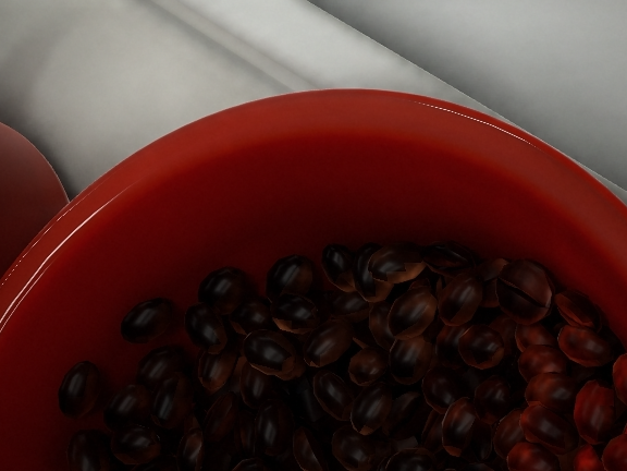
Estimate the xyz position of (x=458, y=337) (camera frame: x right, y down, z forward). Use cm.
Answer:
(2.5, 1.8, 39.3)

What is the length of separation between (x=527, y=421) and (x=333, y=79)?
0.270 ft

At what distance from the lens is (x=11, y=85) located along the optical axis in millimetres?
493

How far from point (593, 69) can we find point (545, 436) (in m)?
0.086

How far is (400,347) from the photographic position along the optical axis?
0.399 metres

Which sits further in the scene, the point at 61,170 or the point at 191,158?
the point at 61,170

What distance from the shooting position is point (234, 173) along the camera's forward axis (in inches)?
15.48

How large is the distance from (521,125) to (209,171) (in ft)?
0.228

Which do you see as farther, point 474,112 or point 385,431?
point 385,431

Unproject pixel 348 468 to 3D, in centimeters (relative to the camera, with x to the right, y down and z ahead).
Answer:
(0.6, 4.2, 40.5)

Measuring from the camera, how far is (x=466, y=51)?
0.441 m

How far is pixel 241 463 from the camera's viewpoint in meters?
0.405

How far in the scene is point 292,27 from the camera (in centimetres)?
42.6

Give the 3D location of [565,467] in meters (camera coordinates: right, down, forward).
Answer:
(0.042, 0.038, 0.376)

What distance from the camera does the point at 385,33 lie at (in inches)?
17.78

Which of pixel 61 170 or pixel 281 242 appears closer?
pixel 281 242

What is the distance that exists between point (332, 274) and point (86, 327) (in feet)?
0.151

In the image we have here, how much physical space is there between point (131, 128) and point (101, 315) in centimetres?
7.3

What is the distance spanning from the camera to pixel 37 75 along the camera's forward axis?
490 mm

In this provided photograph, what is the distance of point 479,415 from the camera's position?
0.389 meters

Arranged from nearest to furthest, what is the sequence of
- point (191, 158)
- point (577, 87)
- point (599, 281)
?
point (599, 281) < point (191, 158) < point (577, 87)

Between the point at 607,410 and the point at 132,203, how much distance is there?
0.301 feet

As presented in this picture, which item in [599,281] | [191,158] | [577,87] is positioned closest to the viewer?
[599,281]
